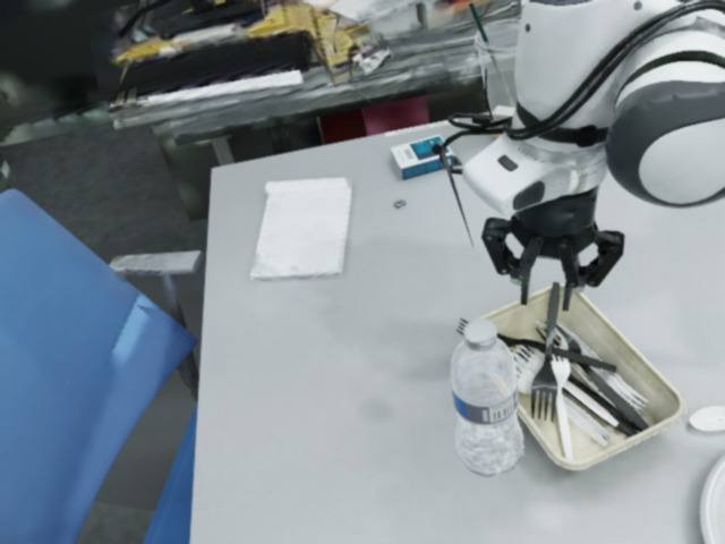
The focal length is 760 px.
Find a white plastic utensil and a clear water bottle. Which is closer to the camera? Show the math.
White plastic utensil: pixel (607, 417), depth ~ 79.4 cm
Clear water bottle: pixel (482, 375), depth ~ 67.7 cm
Compare the depths: 67.7 < 79.4
Closer: clear water bottle
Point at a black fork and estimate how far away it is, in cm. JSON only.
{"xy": [540, 380], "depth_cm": 82.9}
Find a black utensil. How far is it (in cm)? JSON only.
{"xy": [600, 383], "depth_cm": 82.6}
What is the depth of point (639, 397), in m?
0.802
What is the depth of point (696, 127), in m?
0.501
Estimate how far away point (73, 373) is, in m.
1.111
